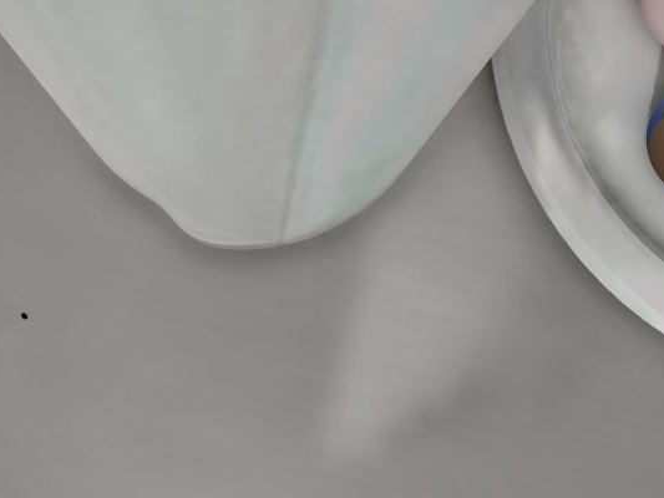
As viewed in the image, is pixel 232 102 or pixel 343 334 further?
pixel 343 334

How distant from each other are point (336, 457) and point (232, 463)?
3.2cm

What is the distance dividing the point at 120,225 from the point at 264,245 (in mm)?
46

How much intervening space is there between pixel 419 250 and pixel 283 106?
0.164 meters

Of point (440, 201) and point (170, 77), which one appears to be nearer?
point (170, 77)

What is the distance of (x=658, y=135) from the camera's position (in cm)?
27.7

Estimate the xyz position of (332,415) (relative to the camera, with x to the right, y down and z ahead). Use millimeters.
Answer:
(0, 52, 270)

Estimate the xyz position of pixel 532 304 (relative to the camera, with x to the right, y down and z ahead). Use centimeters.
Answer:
(6.5, 1.8, 27.9)

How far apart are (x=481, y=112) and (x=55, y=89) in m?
0.152

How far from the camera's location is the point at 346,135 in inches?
5.75

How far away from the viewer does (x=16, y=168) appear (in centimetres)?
27.1

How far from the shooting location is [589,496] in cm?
27.3

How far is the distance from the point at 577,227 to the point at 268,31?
19.2cm

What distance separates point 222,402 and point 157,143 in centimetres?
14.0

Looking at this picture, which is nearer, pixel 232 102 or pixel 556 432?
pixel 232 102

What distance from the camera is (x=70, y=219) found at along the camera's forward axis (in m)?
0.271

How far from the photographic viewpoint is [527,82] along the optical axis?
27.0 centimetres

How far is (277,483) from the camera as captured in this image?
0.266 meters

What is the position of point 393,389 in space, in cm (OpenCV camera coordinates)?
(1.9, 4.4, 27.2)

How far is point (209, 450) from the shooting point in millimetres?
266

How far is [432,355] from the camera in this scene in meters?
0.275
